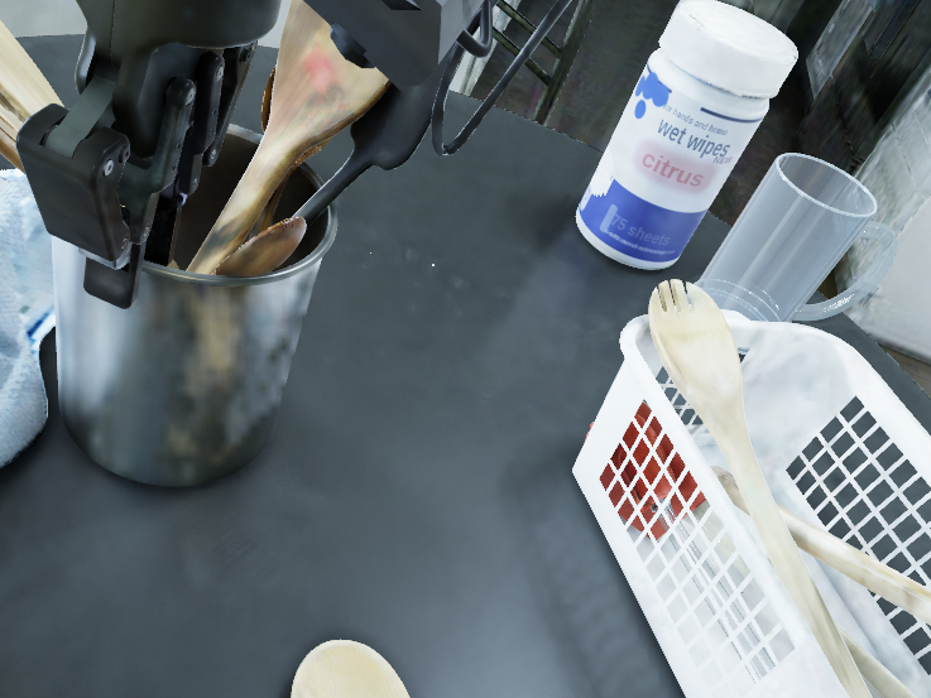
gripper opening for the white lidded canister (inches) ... 4.1
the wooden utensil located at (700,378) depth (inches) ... 21.6
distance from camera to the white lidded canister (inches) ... 29.6
